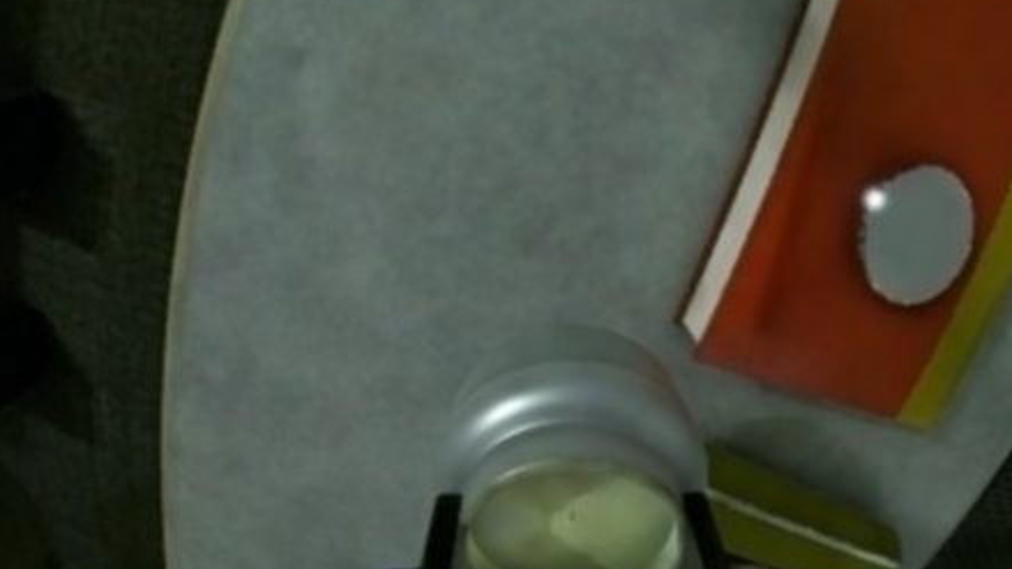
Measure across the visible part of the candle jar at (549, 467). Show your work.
True span ~ 6.6 cm
Edges: (442, 430), (686, 514)
Span in pixels = sqrt((686 - 442)**2 + (514 - 430)**2) = 258 px
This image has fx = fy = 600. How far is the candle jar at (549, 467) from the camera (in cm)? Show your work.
Depth = focal length * true span / span in pixels = 600 * 6.6 / 258 = 15.3 cm
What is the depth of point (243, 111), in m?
0.254
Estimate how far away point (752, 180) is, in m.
0.258
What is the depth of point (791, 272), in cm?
24.2
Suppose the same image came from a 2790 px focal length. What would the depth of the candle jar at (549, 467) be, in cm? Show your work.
Depth = focal length * true span / span in pixels = 2790 * 6.6 / 258 = 71.4 cm
